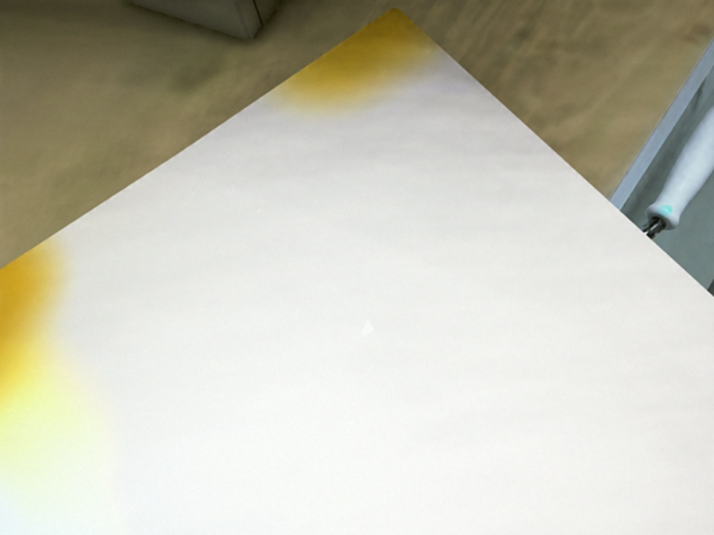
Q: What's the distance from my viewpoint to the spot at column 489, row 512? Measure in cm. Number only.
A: 27.9
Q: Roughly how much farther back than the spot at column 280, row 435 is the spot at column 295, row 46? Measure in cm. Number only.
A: 17.1
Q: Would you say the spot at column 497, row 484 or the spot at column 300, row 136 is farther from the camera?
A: spot at column 300, row 136
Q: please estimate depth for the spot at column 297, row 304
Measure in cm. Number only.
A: 31.6
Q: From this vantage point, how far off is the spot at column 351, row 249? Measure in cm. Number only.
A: 32.3
